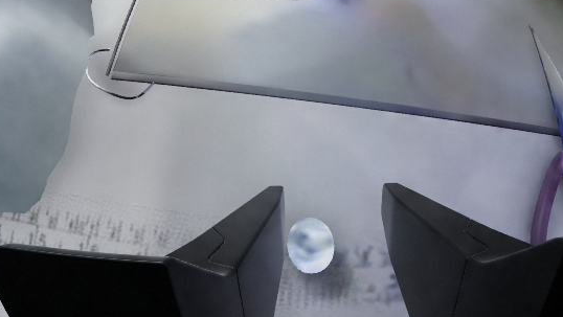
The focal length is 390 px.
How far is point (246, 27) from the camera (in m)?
0.185
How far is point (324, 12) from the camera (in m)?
0.198
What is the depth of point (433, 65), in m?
0.196
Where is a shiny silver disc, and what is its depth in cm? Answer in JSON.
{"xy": [306, 244], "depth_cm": 14.0}
